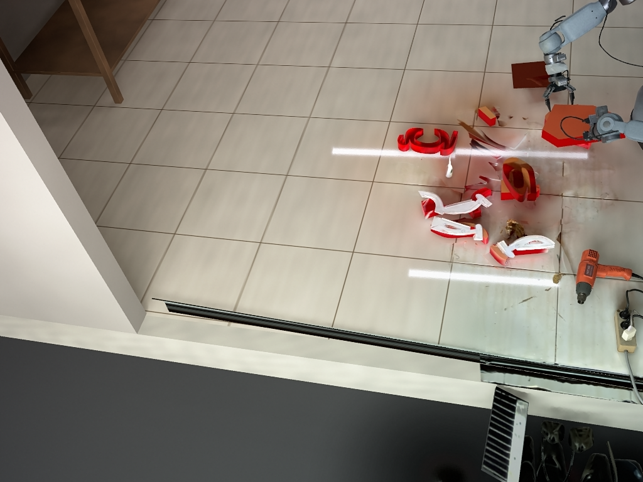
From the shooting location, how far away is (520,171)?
2.991 m

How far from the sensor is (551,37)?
3.057m

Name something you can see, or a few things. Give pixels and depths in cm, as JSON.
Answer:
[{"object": "red letter shell", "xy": [448, 148], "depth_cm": 327.0}, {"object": "hollow oval ring", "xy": [520, 176], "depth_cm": 297.0}, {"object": "white red sign letter", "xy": [517, 245], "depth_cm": 279.8}, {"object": "orange heat gun", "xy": [589, 265], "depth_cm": 265.4}, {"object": "striped rectangular slab", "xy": [498, 440], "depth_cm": 235.7}]

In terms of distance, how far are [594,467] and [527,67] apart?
204.4 centimetres

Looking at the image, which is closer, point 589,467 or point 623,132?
point 589,467

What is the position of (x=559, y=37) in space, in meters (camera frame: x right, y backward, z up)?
(1.032, -3.067, 0.885)

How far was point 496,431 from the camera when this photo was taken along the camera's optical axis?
7.787 ft

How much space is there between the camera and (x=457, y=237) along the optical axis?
2.922 metres

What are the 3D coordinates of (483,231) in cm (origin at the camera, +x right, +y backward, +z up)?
(65.8, -287.4, 3.7)

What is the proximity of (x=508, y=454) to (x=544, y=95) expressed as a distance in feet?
5.310

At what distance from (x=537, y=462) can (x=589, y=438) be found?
191 millimetres

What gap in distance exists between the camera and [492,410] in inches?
95.07

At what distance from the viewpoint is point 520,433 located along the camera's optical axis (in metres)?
2.368

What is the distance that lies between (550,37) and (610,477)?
181.7 cm

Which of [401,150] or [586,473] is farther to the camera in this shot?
[401,150]

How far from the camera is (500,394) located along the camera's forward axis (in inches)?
96.29

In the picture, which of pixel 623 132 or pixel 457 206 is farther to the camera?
pixel 457 206

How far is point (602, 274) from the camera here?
8.740ft
